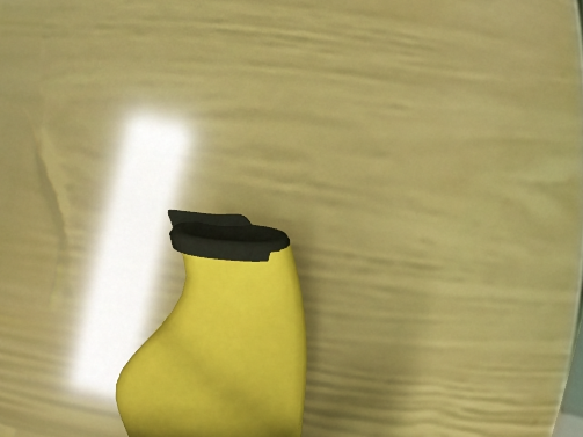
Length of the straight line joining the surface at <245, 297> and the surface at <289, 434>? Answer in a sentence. The real-world distance between the surface at <245, 297> and the surface at <289, 434> is approximately 5.3 cm.
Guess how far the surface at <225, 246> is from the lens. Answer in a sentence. In this image, the depth of the surface at <225, 246> is roughly 15.3 cm.
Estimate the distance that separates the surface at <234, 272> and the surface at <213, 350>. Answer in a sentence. The vector from the surface at <234, 272> to the surface at <213, 350> has a length of 2.6 cm.
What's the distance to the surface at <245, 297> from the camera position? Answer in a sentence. The z-distance from the camera to the surface at <245, 297> is 15.4 cm.
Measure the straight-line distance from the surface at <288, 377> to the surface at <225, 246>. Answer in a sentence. The estimated distance from the surface at <225, 246> to the surface at <288, 377> is 4.8 cm.
